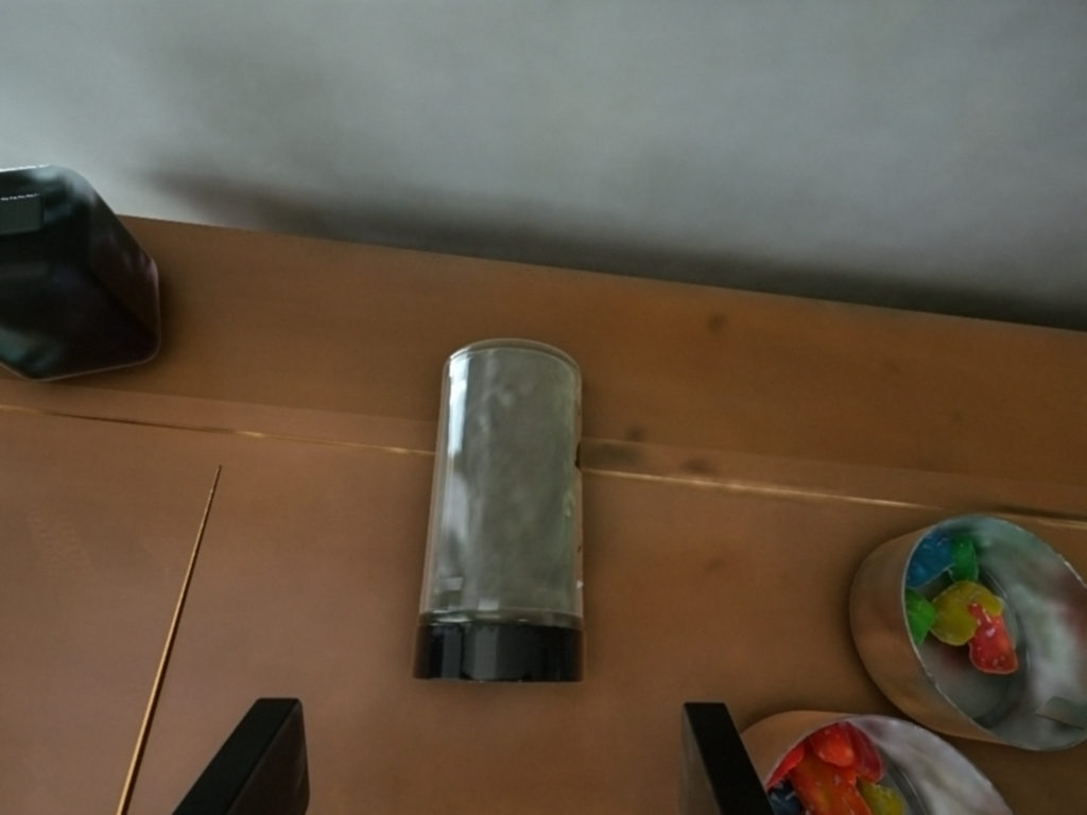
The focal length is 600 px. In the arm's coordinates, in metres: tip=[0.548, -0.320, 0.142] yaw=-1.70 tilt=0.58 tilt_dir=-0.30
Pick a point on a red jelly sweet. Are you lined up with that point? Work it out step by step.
Red jelly sweet: at (991, 649)
Going straight down, the gripper lands at: (486, 707)
Gap right in the image: about 0.151 m
Gap up in the image: about 0.015 m
Image right, in the arm's axes = (cos(yaw), sin(yaw)) = (cos(-1.70), sin(-1.70)) = (-0.129, -0.992)
Image up, in the arm's axes = (-sin(yaw), cos(yaw)) = (0.992, -0.129)
Move = gap right * image right + gap up * image up = 0.151 * (-0.129, -0.992) + 0.015 * (0.992, -0.129) = (-0.005, -0.152) m
Goal = tip + move = (0.548, -0.320) + (-0.005, -0.152) = (0.543, -0.472) m
Distance to move = sqrt((-0.005)^2 + (-0.152)^2) = 0.152 m
Lined up (within 0.02 m)? 0.152 >= 0.02, so no
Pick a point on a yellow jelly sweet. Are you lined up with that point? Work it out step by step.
Yellow jelly sweet: at (949, 626)
Going straight down, the gripper lands at: (486, 707)
Gap right in the image: about 0.140 m
Gap up in the image: about 0.021 m
Image right, in the arm's axes = (cos(yaw), sin(yaw)) = (cos(-1.70), sin(-1.70)) = (-0.129, -0.992)
Image up, in the arm's axes = (-sin(yaw), cos(yaw)) = (0.992, -0.129)
Move = gap right * image right + gap up * image up = 0.140 * (-0.129, -0.992) + 0.021 * (0.992, -0.129) = (0.003, -0.142) m
Goal = tip + move = (0.548, -0.320) + (0.003, -0.142) = (0.551, -0.462) m
Distance to move = sqrt(0.003^2 + (-0.142)^2) = 0.142 m
Lined up (within 0.02 m)? 0.142 >= 0.02, so no
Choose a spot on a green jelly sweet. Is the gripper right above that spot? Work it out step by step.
Green jelly sweet: at (963, 556)
Going straight down, the gripper lands at: (486, 707)
Gap right in the image: about 0.148 m
Gap up in the image: about 0.042 m
Image right, in the arm's axes = (cos(yaw), sin(yaw)) = (cos(-1.70), sin(-1.70)) = (-0.129, -0.992)
Image up, in the arm's axes = (-sin(yaw), cos(yaw)) = (0.992, -0.129)
Move = gap right * image right + gap up * image up = 0.148 * (-0.129, -0.992) + 0.042 * (0.992, -0.129) = (0.023, -0.152) m
Goal = tip + move = (0.548, -0.320) + (0.023, -0.152) = (0.571, -0.472) m
Distance to move = sqrt(0.023^2 + (-0.152)^2) = 0.154 m
Lined up (within 0.02 m)? 0.154 >= 0.02, so no
